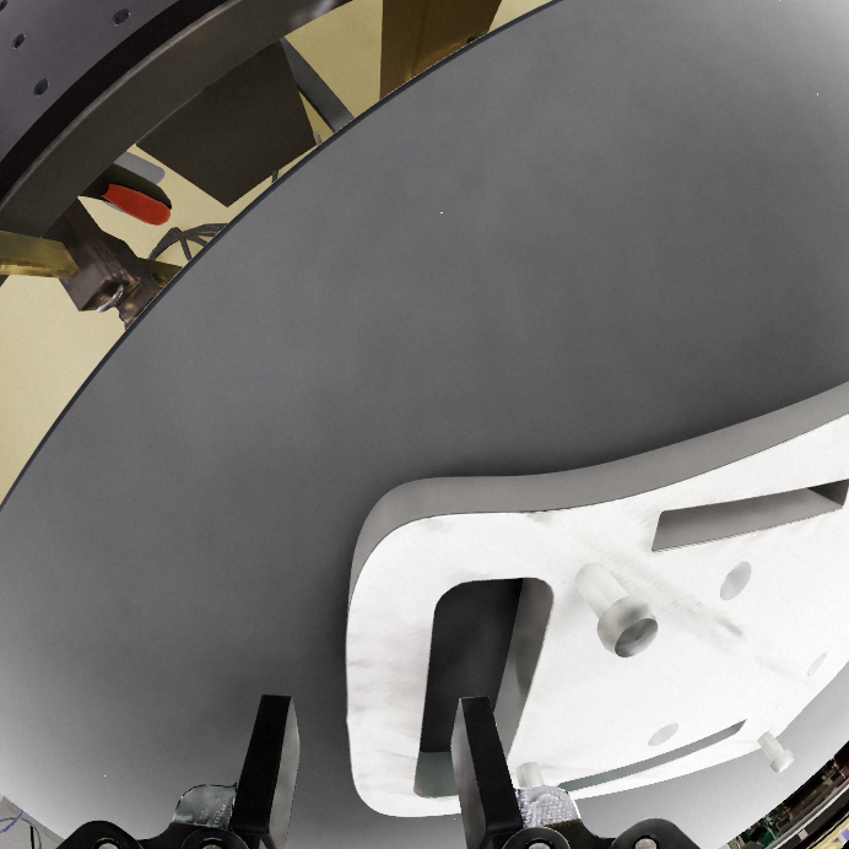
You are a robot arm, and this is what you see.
The spot at column 475, row 366 lies ahead of the gripper tips, along the gripper axis, by 3 cm.
To be in line with the white board at column 726, row 589, the fingertips should slide 10 cm right.
The fingertips will meet the spot at column 541, row 387 after a gripper-frame move of 4 cm right, 8 cm up and 3 cm forward.
